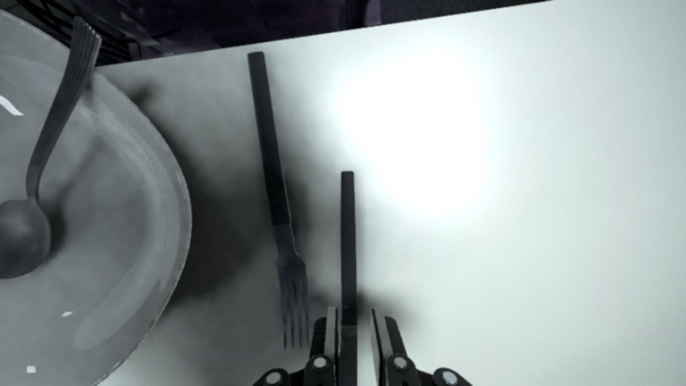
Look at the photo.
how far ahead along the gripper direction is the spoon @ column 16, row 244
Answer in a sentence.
Along where the gripper points, the separation between its tips and the spoon @ column 16, row 244 is 2.1 centimetres.

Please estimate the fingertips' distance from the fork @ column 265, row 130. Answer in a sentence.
From the end effector fingertips to the fork @ column 265, row 130 it is 13.2 centimetres.

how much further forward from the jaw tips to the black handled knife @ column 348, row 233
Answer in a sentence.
The fingertips would draw level with the black handled knife @ column 348, row 233 after a forward move of 2.2 centimetres.

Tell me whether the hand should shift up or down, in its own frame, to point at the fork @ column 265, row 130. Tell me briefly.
It's up.

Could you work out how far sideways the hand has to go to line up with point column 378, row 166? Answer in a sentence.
The left/right displacement of point column 378, row 166 relative to the tool tip is 1.7 centimetres to the right.

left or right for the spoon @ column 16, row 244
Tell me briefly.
The spoon @ column 16, row 244 lies to the gripper's left.

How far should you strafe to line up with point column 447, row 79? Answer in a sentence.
Measured sideways from the fingers, the position of point column 447, row 79 is 6.1 centimetres to the right.

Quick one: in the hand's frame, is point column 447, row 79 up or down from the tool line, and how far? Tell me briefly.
Shift 15.1 centimetres up.

